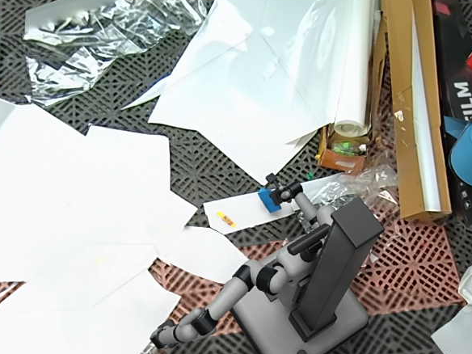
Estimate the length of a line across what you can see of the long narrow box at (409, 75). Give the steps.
Physical size ≈ 25.2 cm
Endpoints: (391, 77), (439, 74)
Apparent size = √((439 - 391)² + (77 - 74)²) = 48 px
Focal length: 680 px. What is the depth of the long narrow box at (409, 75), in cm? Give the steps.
Distance = focal length × physical size / apparent size = 680 × 25.2 / 48 = 357.0 cm
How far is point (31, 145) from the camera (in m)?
3.420
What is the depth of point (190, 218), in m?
3.278
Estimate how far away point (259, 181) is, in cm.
339.2
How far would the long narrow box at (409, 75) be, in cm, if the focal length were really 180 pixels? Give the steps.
Distance = focal length × physical size / apparent size = 180 × 25.2 / 48 = 94.5 cm
